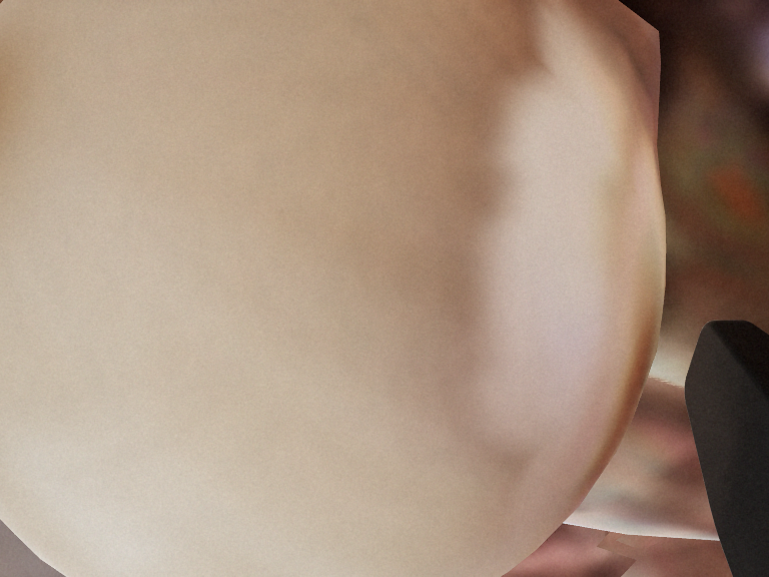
How far in front of the tool tip does the spot at <678, 145> sit along the gripper's pointing direction, ignoring sideways offset?
3.0 cm
How far in front of the tool tip does the spot at <693, 264> sit along the gripper's pointing direction, ignoring sideways offset?
1.7 cm
Sideways, where's the spot at <693, 264> compared to the fingertips?
Right: 4.9 cm
Horizontal alignment with the spot at <678, 145> requires moving which way, left or right?
Right
